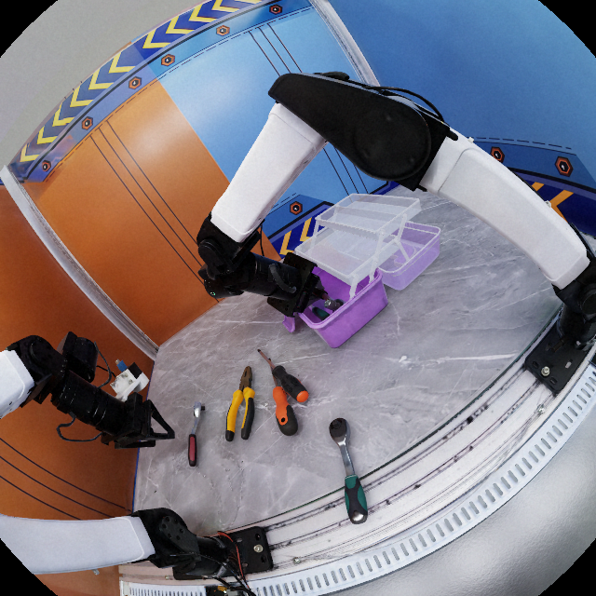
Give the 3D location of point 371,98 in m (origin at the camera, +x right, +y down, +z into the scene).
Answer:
(0.049, -0.133, 0.136)

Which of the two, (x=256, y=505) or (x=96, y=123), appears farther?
(x=96, y=123)

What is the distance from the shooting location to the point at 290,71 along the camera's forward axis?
0.624 m

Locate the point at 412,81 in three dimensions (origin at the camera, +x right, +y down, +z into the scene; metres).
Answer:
(0.332, -0.631, 0.535)

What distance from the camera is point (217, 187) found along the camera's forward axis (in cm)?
75.1

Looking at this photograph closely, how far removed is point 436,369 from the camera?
0.330 metres

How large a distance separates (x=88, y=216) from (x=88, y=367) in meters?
0.646

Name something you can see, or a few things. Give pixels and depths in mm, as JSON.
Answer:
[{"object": "black screwdriver", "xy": [298, 395], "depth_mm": 392}]

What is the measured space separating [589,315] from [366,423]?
1.038 feet

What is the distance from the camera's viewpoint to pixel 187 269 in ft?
2.771

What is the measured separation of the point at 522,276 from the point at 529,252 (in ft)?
0.765

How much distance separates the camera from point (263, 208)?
0.271m

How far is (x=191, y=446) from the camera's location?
417 millimetres

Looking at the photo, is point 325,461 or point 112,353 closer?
point 325,461

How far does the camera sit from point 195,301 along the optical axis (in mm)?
905

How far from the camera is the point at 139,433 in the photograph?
11.58 inches

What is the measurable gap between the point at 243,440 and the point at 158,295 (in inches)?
25.79
